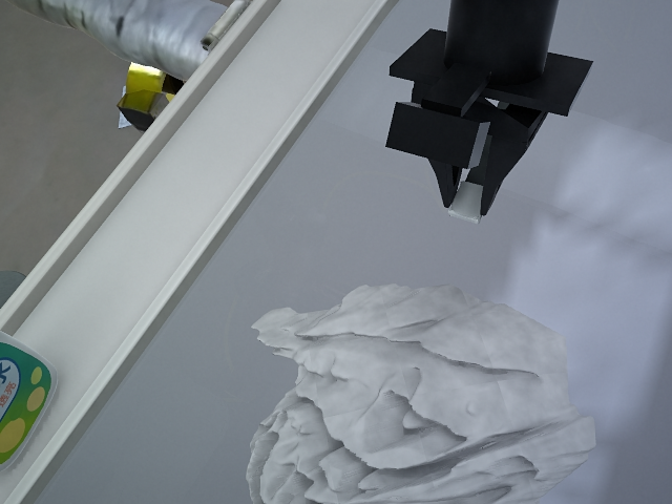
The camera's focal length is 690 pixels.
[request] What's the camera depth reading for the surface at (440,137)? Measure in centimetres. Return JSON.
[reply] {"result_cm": 32.3}
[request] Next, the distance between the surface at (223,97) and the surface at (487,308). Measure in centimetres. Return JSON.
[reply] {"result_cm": 30.7}
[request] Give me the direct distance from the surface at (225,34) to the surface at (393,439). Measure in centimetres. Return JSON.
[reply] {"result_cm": 40.4}
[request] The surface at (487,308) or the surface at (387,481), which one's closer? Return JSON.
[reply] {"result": "surface at (387,481)"}
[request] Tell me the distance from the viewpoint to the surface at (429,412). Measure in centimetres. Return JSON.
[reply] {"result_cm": 41.9}
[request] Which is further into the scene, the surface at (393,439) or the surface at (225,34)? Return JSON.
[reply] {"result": "surface at (225,34)"}
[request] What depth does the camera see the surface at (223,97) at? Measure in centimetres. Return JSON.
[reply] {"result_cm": 61.7}
